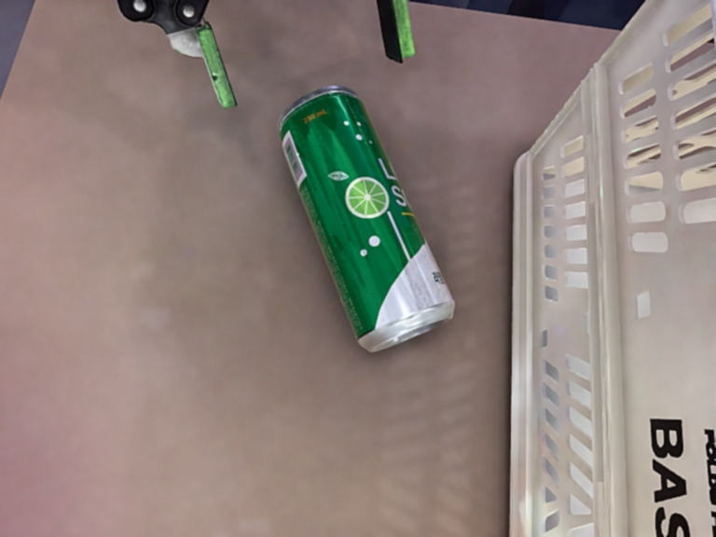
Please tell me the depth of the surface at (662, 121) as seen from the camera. 174 millimetres
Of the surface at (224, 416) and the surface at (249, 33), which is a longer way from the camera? the surface at (249, 33)
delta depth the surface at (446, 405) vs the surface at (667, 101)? 101 millimetres
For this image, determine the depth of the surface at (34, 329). 270 millimetres
